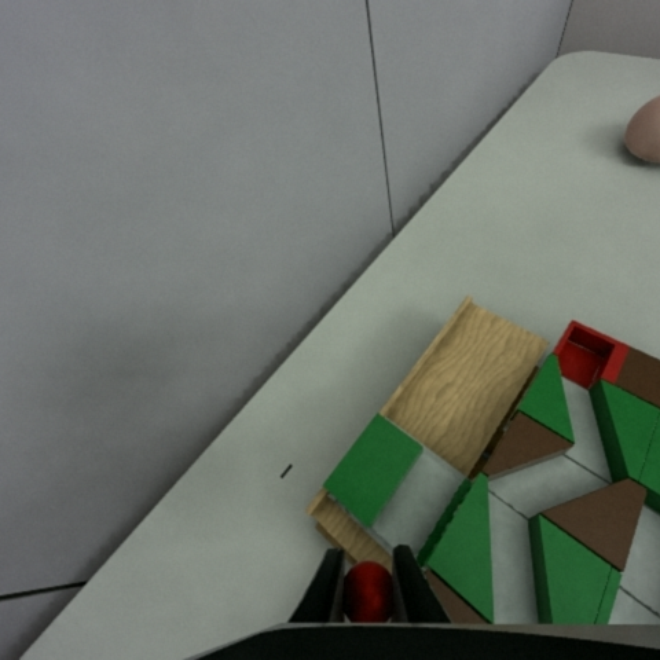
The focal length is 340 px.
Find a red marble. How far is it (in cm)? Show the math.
Pixel: (367, 580)
Opposite edges: (343, 591), (392, 591)
Apparent size = 392 - 343 = 49 px
True size ≈ 1.5 cm
Distance from the camera = focal length × true size / apparent size = 340 × 1.5 / 49 = 10.4 cm
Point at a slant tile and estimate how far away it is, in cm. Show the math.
Pixel: (578, 417)
Opposite edges: (568, 459), (607, 382)
Apparent size = √((607 - 568)² + (459 - 382)²) = 86 px
True size ≈ 4.9 cm
Distance from the camera = focal length × true size / apparent size = 340 × 4.9 / 86 = 19.4 cm
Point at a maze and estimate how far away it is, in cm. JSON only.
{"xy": [458, 395], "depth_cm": 20.7}
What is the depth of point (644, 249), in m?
0.29
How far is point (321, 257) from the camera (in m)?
0.30
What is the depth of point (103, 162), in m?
0.15
